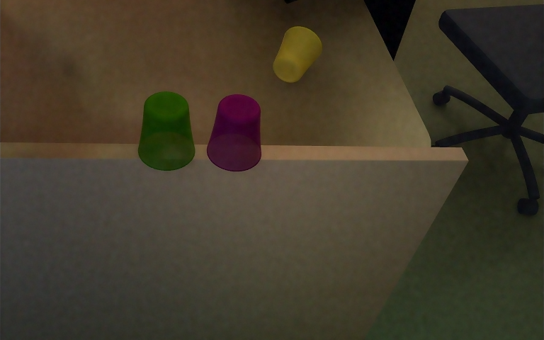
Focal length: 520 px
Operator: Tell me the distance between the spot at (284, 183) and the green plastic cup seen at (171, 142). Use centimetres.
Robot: distance from the spot at (284, 183) to the green plastic cup seen at (171, 142) is roughly 19.2 cm
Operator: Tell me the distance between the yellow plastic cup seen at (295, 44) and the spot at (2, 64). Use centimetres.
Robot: distance from the yellow plastic cup seen at (295, 44) to the spot at (2, 64) is roughly 50.4 cm
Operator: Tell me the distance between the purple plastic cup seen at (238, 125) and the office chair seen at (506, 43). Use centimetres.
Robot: distance from the purple plastic cup seen at (238, 125) to the office chair seen at (506, 43) is roughly 133.1 cm
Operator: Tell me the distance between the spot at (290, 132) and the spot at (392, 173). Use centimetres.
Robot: distance from the spot at (290, 132) to the spot at (392, 173) is roughly 18.4 cm
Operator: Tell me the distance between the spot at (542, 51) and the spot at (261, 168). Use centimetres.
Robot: distance from the spot at (542, 51) to the spot at (261, 168) is roughly 132.7 cm
